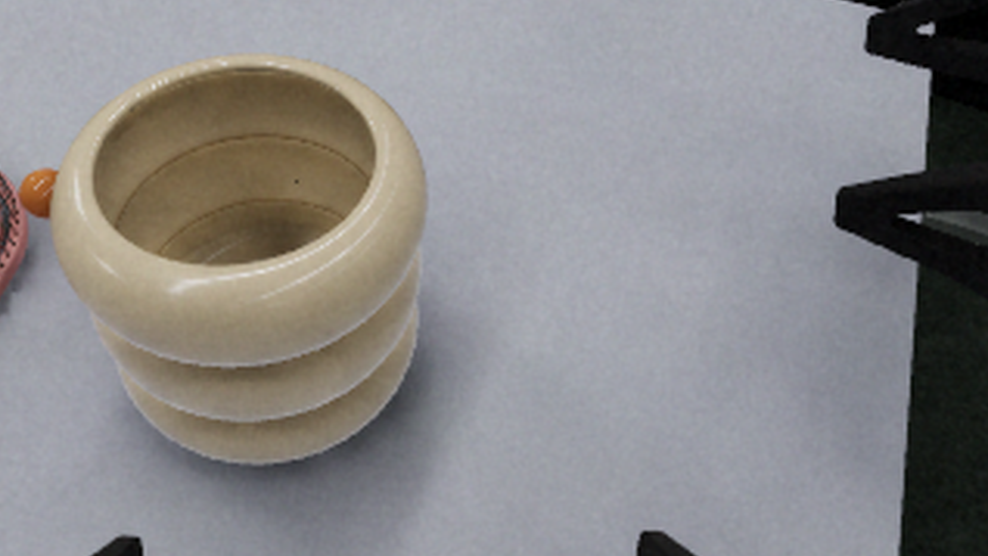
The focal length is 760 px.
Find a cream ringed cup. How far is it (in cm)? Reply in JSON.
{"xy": [287, 175], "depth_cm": 27.8}
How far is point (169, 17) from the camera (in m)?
0.40
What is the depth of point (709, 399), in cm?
26.8
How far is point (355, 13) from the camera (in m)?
0.41
